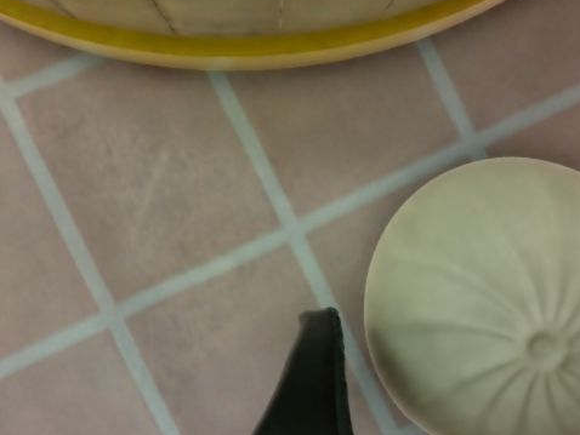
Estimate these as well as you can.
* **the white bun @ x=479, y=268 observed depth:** 4.0 inches
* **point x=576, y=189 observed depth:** 4.2 inches
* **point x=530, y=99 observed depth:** 5.3 inches
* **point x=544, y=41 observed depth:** 5.3 inches
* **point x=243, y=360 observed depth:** 5.3 inches
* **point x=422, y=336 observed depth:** 4.1 inches
